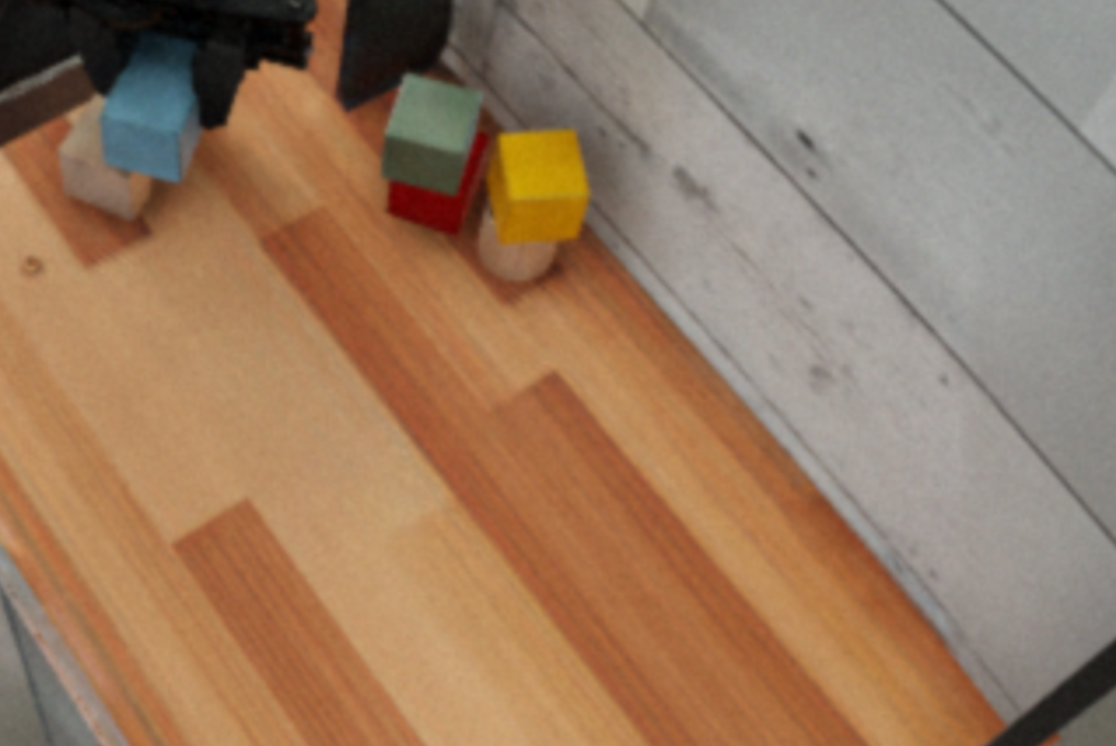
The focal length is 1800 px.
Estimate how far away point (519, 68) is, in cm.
67.9
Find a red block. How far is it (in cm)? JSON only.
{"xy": [442, 218], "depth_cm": 67.8}
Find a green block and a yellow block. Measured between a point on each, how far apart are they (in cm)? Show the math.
Green block: pixel (428, 138), depth ~ 63.8 cm
Yellow block: pixel (540, 173), depth ~ 63.3 cm
Offset across the image ~ 4.1 cm
Depth offset = 63.8 - 63.3 = 0.5 cm
Total distance = sqrt(offset across the image**2 + depth offset**2) = sqrt(4.1**2 + 0.5**2) = 4.1 cm
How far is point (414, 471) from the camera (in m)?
0.633
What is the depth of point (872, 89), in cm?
50.9
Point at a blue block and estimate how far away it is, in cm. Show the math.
Location: (134, 141)
Edges: (109, 93), (199, 116)
Span in pixels = sqrt((199 - 109)**2 + (116 - 93)**2) = 93 px
Physical span ~ 3.1 cm
Depth = focal length * physical span / span in pixels = 1800 * 3.1 / 93 = 60.0 cm
